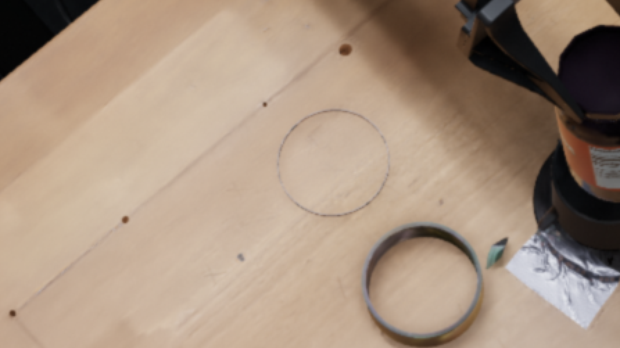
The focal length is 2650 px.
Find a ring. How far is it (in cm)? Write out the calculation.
Position in the image: (391, 332)
Edge pixels: (403, 224), (443, 345)
Apparent size = sqrt((443 - 403)**2 + (345 - 224)**2) = 127 px
Physical size ~ 8.6 cm
Distance from the camera = focal length * physical size / apparent size = 2650 * 8.6 / 127 = 179.4 cm
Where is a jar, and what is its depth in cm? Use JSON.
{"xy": [617, 125], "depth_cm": 159.0}
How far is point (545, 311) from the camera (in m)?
1.805
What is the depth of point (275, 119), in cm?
186.8
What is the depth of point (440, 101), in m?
1.859
